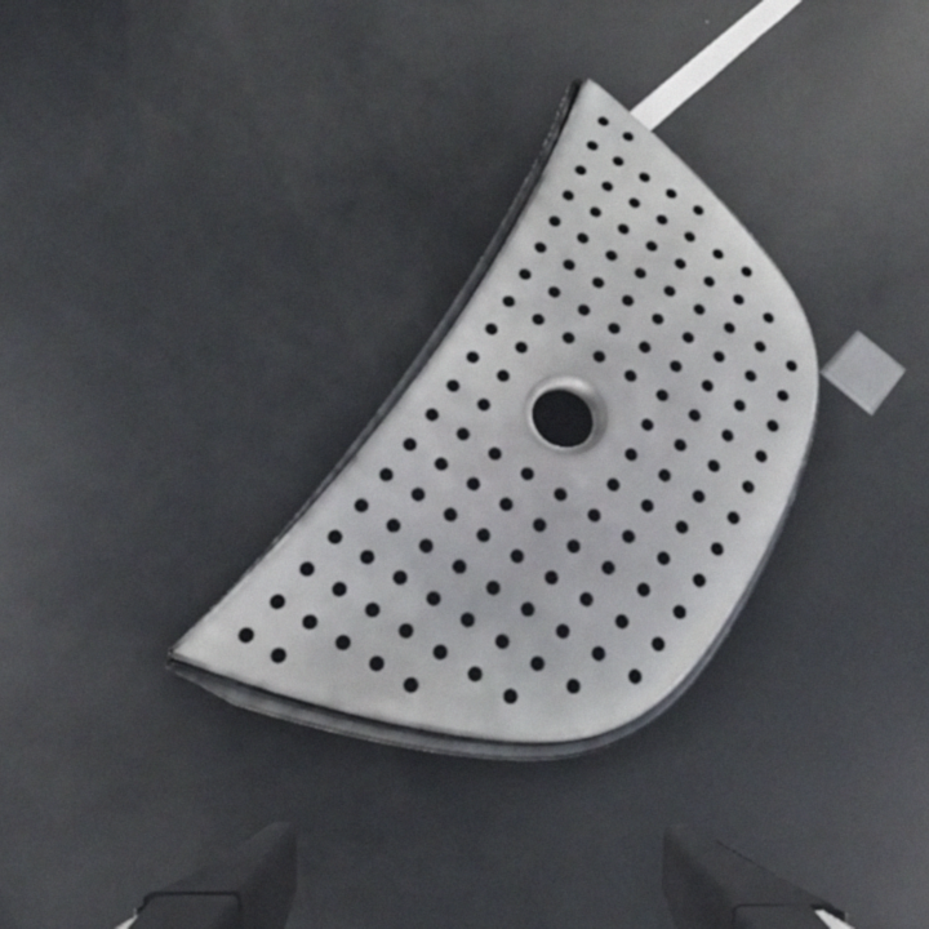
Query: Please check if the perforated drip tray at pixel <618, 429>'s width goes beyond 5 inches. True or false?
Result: False
